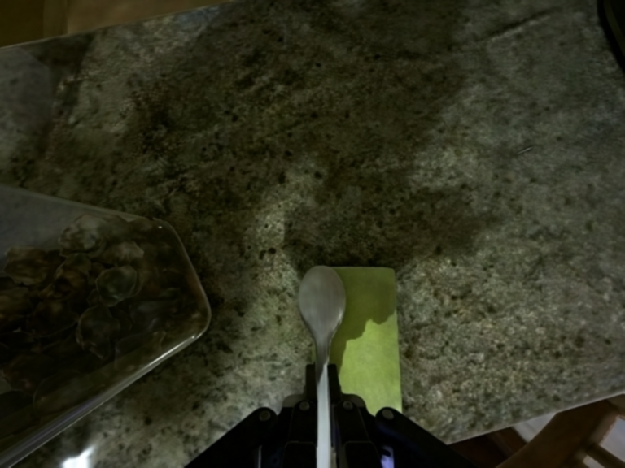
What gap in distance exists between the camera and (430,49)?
0.668ft

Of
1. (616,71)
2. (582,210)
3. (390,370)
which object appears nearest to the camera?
(390,370)

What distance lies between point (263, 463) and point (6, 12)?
2.483 feet

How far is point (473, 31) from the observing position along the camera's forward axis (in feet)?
0.679

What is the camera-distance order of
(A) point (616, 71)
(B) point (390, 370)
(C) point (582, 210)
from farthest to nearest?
(A) point (616, 71), (C) point (582, 210), (B) point (390, 370)

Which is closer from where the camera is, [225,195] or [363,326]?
[363,326]

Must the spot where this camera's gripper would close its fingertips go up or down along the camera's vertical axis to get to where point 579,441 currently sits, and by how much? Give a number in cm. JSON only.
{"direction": "down", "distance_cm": 31.0}

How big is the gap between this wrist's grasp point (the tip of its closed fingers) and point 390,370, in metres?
0.053

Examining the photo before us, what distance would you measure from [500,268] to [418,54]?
243 millimetres

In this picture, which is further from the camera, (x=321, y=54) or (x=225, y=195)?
(x=321, y=54)

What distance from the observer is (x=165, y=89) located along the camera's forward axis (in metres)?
0.197

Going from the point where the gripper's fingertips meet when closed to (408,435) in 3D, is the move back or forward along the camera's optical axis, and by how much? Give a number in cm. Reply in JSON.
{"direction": "back", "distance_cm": 5.7}

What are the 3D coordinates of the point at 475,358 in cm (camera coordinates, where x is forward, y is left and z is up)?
(16.2, -14.5, -11.1)

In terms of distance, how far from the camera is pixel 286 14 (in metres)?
0.210

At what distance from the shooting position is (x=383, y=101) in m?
0.195

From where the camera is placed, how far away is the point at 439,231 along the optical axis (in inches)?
6.97

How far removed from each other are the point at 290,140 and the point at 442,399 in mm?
278

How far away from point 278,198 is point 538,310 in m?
0.264

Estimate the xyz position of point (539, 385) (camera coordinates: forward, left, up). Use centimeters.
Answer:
(15.9, -19.8, -13.3)

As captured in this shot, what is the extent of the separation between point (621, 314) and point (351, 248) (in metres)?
0.253

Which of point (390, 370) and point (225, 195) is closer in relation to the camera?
point (390, 370)

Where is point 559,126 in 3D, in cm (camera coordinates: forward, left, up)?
(19.2, -26.0, 11.3)

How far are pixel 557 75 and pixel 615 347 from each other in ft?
0.913

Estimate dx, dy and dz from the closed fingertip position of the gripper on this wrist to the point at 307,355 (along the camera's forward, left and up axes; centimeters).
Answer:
(2.9, 1.2, -0.2)

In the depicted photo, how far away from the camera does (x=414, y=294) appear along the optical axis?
0.169 metres

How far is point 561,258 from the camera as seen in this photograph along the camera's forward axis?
17.4cm

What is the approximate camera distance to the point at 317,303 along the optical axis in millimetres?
128
